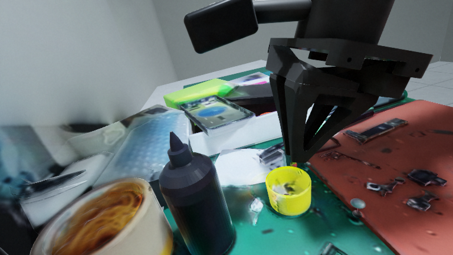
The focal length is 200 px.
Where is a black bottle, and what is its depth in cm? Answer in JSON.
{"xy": [183, 194], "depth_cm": 13.0}
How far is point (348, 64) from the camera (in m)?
0.10
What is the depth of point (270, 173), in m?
0.20
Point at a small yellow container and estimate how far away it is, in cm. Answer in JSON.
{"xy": [301, 193], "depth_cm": 16.7}
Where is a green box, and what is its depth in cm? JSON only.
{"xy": [185, 95], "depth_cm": 42.8}
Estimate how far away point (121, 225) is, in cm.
15.4
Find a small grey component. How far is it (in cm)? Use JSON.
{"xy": [416, 202], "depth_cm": 15.8}
